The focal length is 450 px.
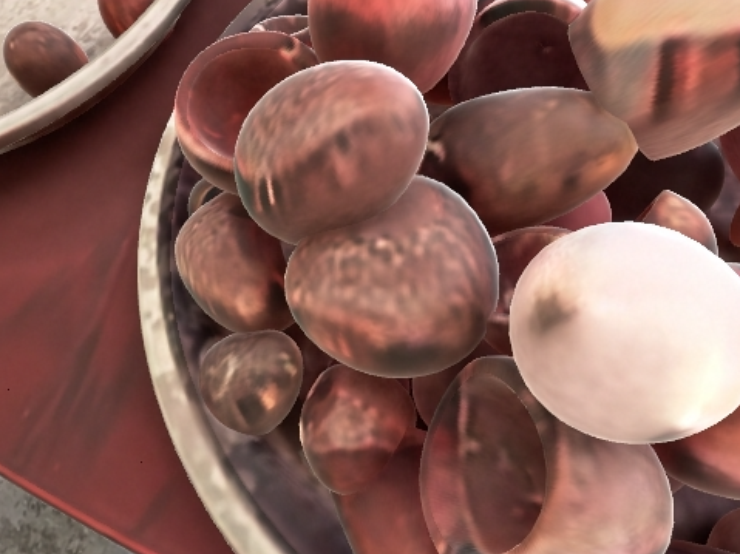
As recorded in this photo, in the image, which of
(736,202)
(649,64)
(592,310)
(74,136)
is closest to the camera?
(592,310)

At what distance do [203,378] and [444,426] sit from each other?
64mm

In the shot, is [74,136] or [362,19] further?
[74,136]

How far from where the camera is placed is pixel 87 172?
0.174m

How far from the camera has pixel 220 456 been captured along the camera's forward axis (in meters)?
0.112

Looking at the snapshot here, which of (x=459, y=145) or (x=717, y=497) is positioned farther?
(x=717, y=497)

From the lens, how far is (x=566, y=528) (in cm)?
6.9

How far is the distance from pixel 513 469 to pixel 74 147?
0.200 meters

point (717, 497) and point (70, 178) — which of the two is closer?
point (717, 497)

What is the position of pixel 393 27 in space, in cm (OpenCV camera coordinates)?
(0.4, -5.1, 9.1)

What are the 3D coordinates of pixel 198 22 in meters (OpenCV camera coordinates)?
(-0.080, -0.117, 0.195)

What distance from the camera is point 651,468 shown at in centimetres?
7.8

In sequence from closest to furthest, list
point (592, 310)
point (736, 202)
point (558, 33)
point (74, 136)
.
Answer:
point (592, 310)
point (558, 33)
point (736, 202)
point (74, 136)

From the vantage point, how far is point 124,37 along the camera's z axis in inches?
6.16

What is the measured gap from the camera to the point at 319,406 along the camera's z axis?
0.114 metres

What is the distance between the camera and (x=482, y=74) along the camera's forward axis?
0.416ft

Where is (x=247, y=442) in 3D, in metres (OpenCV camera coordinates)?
(-0.034, 0.045, 0.119)

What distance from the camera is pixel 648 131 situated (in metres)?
0.094

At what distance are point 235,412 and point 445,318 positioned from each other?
0.063 meters

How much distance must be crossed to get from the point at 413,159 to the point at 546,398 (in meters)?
0.042

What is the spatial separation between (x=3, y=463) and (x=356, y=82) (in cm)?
17.0

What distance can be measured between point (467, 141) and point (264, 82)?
0.057 meters

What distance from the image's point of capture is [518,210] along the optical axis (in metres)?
0.102
